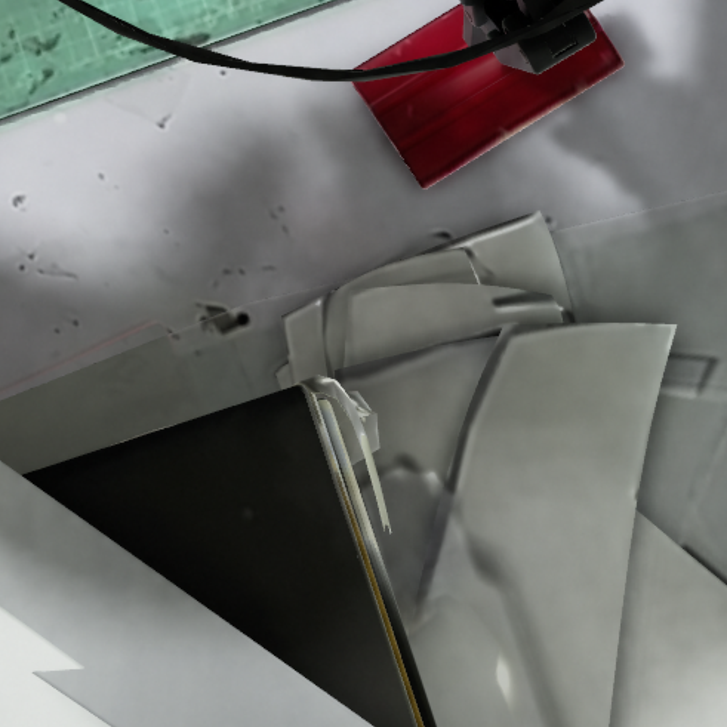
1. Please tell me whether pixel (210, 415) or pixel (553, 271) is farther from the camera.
Pixel (553, 271).
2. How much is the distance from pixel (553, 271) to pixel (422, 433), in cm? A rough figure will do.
9 centimeters.
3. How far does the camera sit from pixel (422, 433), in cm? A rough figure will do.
111 centimeters.
